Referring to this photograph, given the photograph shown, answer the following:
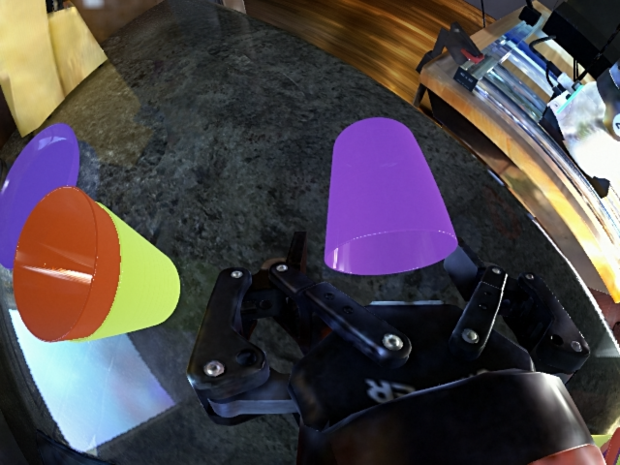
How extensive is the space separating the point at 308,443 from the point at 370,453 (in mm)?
20

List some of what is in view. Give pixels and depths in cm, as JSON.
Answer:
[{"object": "orange cup", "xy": [72, 264], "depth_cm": 13.2}, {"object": "green cup", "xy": [135, 294], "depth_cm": 11.7}, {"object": "purple cup", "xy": [363, 219], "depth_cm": 12.6}]

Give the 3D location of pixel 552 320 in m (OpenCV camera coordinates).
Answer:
(0.097, 0.035, 0.076)

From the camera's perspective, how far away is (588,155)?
25.8cm

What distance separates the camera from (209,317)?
0.278ft

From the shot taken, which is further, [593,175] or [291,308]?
[593,175]

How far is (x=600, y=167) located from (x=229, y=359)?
533 millimetres

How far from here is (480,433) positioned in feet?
0.093

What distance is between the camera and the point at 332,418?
0.056 meters

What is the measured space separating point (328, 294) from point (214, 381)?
4.7 centimetres

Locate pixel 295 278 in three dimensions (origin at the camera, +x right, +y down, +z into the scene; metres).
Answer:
(-0.006, 0.018, 0.107)

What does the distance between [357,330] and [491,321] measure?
47 millimetres

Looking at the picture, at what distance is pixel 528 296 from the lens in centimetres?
10.2

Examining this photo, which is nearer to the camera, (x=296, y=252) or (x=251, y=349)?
(x=251, y=349)

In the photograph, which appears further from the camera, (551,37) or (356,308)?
(551,37)

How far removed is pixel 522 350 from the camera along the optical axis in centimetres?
6.8

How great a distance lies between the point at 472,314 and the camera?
0.079m

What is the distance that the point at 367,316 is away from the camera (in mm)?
82
